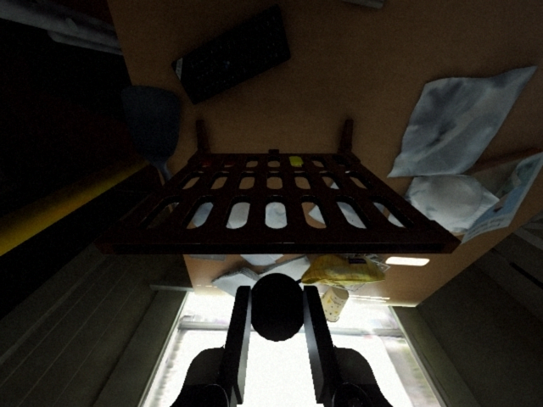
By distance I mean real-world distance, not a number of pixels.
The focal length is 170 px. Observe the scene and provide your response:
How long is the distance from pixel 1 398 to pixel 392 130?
1.145 meters

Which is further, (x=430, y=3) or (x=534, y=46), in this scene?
(x=534, y=46)

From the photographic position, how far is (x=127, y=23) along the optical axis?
0.226m

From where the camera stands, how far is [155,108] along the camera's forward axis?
27.5 cm

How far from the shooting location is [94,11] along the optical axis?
0.721 metres

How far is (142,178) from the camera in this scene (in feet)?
3.862

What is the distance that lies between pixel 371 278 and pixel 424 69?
41.1cm

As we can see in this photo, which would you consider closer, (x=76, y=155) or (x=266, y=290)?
(x=266, y=290)

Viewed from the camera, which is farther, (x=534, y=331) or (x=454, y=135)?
(x=534, y=331)

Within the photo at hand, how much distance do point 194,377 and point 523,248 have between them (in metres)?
1.541

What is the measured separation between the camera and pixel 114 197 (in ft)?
3.890

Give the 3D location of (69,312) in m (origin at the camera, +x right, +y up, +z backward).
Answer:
(-0.736, -0.397, -0.606)

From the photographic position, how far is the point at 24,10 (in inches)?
12.14

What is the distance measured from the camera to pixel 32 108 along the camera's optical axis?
931mm

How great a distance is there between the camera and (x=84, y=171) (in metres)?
1.147

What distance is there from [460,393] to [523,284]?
75.9cm

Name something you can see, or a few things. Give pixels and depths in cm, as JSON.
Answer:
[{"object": "yellow pouch", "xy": [345, 275], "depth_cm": 41.7}, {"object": "napkin", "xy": [459, 107], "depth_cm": 28.0}, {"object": "barrier post", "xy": [11, 224], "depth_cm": 36.3}, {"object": "dark game disc", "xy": [269, 301], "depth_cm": 9.4}, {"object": "black remote", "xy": [198, 78], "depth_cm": 23.9}, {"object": "brown game rack", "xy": [135, 225], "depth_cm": 13.3}]

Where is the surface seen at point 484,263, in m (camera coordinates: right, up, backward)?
(1.265, -0.356, -0.991)
